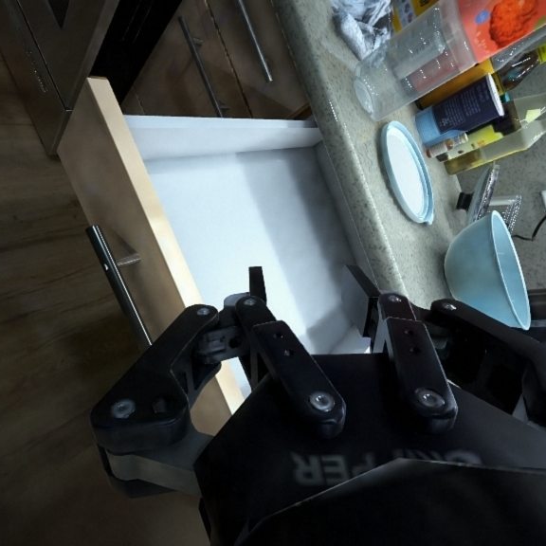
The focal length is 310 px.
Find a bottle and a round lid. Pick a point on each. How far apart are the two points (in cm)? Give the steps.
Bottle: at (495, 22), depth ≈ 36.3 cm
Round lid: at (395, 157), depth ≈ 54.4 cm
Difference across the image ≈ 9.8 cm
Depth difference = 54.4 − 36.3 = 18.1 cm
Straight-line distance = √(difference across the image² + depth difference²) = √(9.8² + 18.1²) = 20.6 cm
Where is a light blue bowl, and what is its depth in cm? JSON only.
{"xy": [484, 252], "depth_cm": 50.2}
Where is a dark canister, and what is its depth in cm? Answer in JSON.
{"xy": [433, 119], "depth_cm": 66.0}
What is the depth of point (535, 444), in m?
0.07
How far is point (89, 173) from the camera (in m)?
0.29
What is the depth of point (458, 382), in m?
0.11
